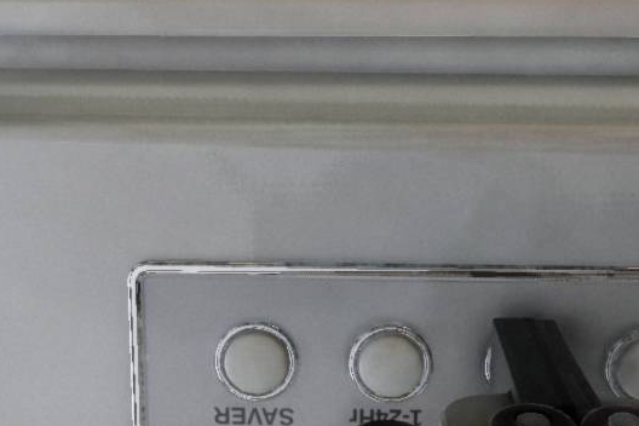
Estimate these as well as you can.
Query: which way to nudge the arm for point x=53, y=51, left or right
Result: Pretty sure it's left.
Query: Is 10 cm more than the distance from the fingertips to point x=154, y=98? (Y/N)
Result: Y.
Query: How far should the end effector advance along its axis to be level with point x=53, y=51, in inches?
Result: Point x=53, y=51 is 0.9 in ahead.
